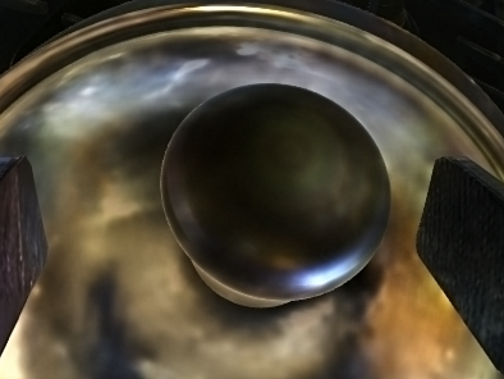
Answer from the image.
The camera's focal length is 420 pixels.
**What's the remaining forward stroke to pixel (33,138)? A rough figure will do.**
4 centimetres

**Would you say pixel (335,28) is less than 30 centimetres from the gripper's fingertips?**
yep

**Identify whether pixel (33,138) is left or right of the gripper in the image.**
left

